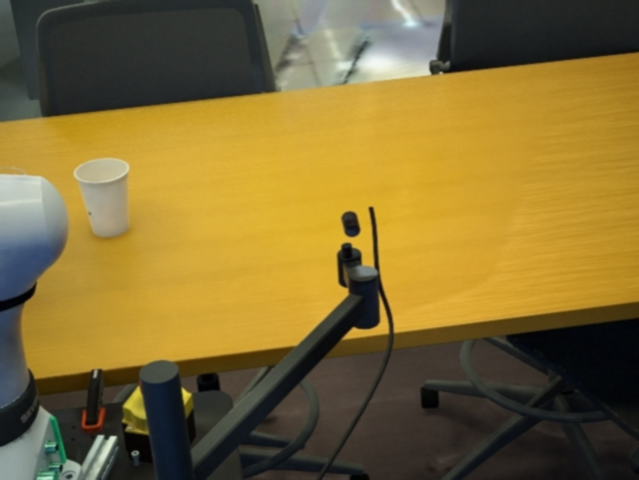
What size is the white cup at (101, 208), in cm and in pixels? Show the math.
Physical size: about 12.9 cm
Edges: (101, 159), (101, 237)
Size in the image = 237 - 159 = 78 px
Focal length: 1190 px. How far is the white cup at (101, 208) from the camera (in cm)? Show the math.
Depth = focal length * physical size / size in the image = 1190 * 12.9 / 78 = 196.8 cm
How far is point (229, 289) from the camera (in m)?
1.789
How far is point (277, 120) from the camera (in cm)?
232.3
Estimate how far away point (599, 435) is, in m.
2.982
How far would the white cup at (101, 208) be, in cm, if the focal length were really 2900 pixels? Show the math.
Depth = focal length * physical size / size in the image = 2900 * 12.9 / 78 = 479.6 cm
